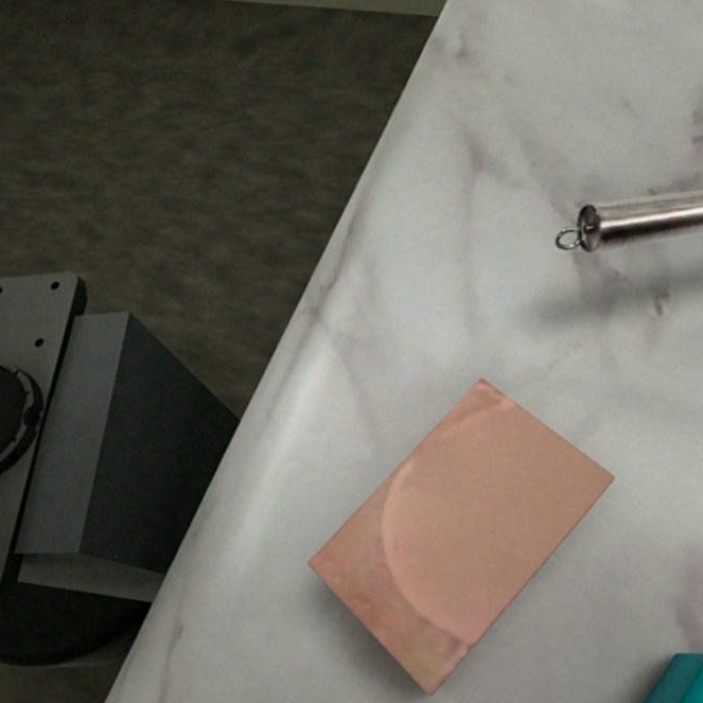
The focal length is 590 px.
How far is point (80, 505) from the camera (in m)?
0.306
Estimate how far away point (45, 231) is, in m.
1.425
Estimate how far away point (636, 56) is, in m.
0.363
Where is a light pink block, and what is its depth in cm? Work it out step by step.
Pixel: (506, 485)
Endpoints: (369, 630), (543, 423)
Span in the image = sqrt((543 - 369)**2 + (630 - 423)**2) = 270 px
Real span ~ 9.7 cm
Distance = focal length * real span / span in the image = 590 * 9.7 / 270 = 21.2 cm
